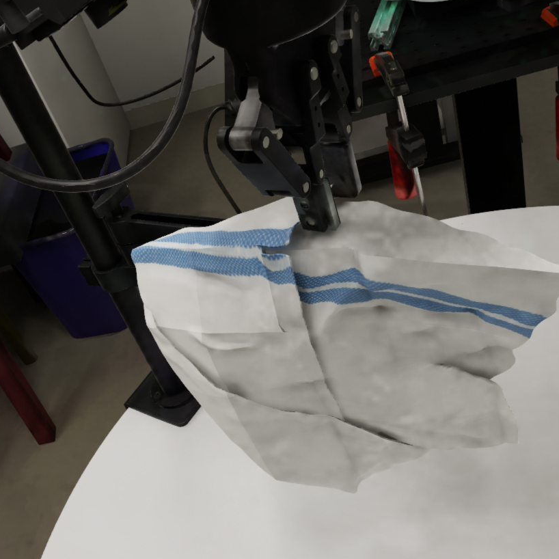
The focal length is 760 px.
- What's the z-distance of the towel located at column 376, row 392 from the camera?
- 50.0 centimeters
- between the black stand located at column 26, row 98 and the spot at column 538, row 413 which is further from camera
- The spot at column 538, row 413
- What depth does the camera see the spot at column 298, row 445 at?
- 54.7 centimeters
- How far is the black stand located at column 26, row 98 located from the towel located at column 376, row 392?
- 34.4 centimeters
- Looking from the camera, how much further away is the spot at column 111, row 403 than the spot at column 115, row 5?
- 146.5 centimeters
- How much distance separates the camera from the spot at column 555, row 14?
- 86.5 centimeters
